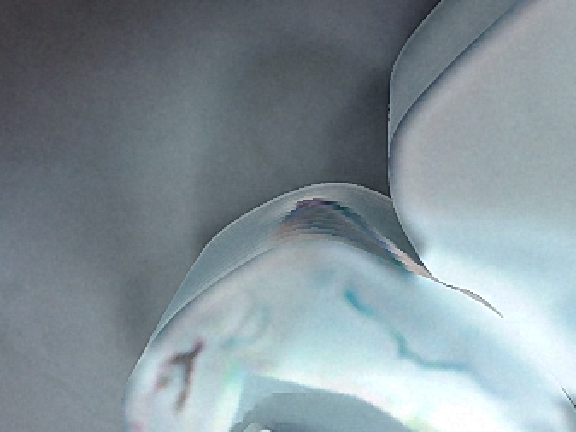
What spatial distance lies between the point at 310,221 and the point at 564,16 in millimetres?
37

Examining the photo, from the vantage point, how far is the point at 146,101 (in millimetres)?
96

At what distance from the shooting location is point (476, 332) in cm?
8.6

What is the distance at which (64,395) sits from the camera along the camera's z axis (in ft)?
0.430

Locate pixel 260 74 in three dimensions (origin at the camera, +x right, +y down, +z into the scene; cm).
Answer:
(-0.3, -1.8, 9.1)

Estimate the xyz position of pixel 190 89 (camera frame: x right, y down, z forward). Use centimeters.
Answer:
(-1.3, -1.7, 9.4)

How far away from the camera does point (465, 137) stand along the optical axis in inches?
2.83

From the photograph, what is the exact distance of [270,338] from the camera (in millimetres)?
83

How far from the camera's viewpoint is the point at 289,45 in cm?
8.8

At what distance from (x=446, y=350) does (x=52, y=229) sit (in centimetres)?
6.4

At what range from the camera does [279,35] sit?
0.288 ft

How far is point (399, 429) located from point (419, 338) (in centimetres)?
1.5

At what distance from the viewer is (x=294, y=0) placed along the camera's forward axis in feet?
0.280

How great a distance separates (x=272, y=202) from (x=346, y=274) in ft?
0.068

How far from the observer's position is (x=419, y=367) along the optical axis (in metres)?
0.087

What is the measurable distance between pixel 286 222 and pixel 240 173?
1.6 cm

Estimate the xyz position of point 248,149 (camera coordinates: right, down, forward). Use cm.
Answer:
(-0.5, -0.9, 9.7)
